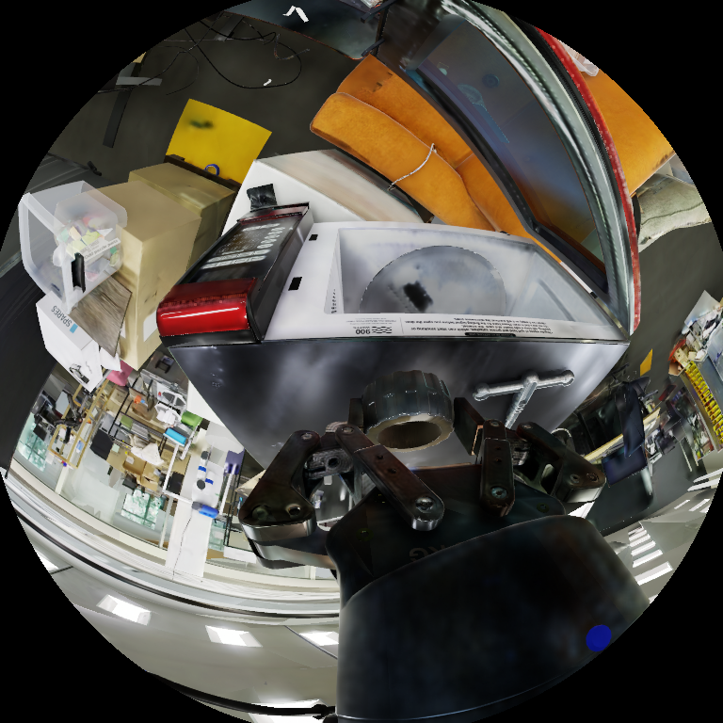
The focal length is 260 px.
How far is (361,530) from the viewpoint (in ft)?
0.212

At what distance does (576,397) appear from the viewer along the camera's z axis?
9.99 inches

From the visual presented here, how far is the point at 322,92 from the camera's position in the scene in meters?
0.773

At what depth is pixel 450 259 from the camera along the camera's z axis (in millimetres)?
364

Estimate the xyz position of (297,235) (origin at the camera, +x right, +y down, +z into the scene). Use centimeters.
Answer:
(-7.5, -14.8, 27.6)

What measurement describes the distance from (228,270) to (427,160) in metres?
0.801

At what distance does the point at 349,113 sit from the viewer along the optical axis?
531 millimetres

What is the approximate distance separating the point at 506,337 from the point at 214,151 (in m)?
1.673

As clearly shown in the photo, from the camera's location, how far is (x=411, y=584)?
3.3 cm

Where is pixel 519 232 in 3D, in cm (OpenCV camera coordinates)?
(46.7, -38.1, 60.7)

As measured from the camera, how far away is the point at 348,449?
101 mm

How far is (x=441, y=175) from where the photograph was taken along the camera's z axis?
0.684 metres

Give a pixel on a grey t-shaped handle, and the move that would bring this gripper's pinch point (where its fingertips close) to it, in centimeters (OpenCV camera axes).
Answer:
[526, 392], offset (13.4, -0.2, 5.3)

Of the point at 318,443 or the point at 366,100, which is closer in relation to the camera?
the point at 318,443

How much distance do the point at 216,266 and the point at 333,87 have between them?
4.443 ft

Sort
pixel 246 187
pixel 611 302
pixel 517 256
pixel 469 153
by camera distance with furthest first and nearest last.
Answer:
pixel 469 153, pixel 517 256, pixel 246 187, pixel 611 302

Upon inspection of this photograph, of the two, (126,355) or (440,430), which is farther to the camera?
(126,355)

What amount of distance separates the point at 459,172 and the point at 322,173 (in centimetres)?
58.8
